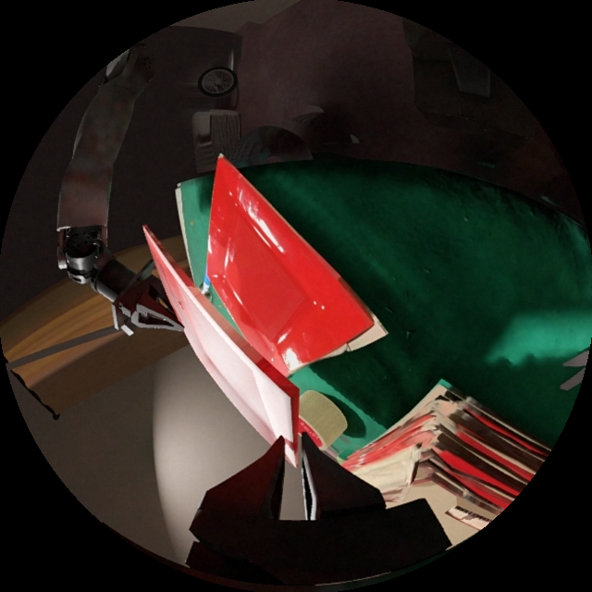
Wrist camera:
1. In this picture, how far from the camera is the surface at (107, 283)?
20.2 centimetres
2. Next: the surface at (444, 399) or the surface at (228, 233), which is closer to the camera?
the surface at (444, 399)
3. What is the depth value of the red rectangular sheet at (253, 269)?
26.1 centimetres
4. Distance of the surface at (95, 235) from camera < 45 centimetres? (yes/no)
yes
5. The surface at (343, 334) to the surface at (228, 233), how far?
21.1 centimetres
